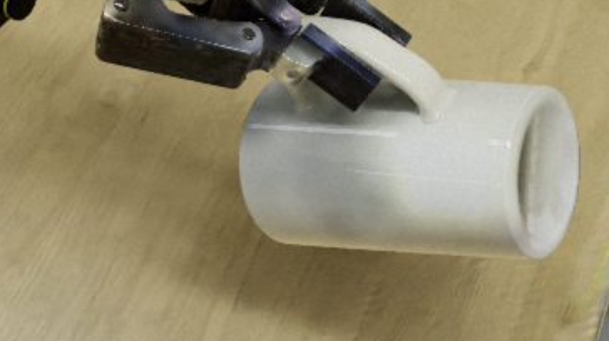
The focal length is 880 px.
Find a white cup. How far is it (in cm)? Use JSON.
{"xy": [362, 179], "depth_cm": 35.5}
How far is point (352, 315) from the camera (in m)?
0.496
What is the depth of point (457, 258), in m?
0.506
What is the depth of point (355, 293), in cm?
50.2
